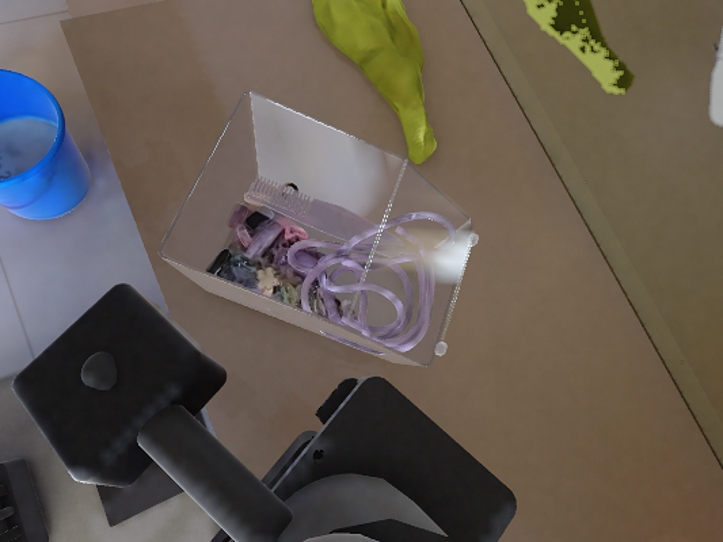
The depth of the green cloth @ (394, 64) is 447 mm.
The distance between the lens and the translucent purple comb @ (330, 216) is 392 mm.
The depth of the surface at (16, 100) is 1034 mm.
The purple coiled cord @ (326, 287) appears at a camera distance of 364 mm.
The camera is separated from the surface at (194, 527) by 866 mm.
From where the picture was taken, the surface at (617, 133) is about 403 mm away.
Of the surface at (630, 256) and the surface at (92, 401), the one farther from the camera is the surface at (630, 256).
